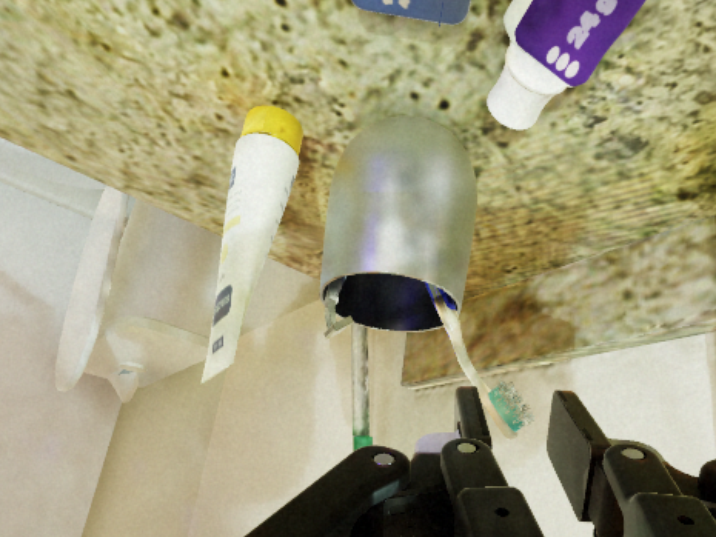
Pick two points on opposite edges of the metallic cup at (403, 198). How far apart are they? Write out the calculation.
Real size ≈ 12.4 cm
Endpoints: (384, 330), (415, 117)
Apparent size = √((415 − 384)² + (330 − 117)²) = 215 px
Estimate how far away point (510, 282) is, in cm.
48.4
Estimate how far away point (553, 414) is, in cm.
16.1
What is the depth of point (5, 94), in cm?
33.3
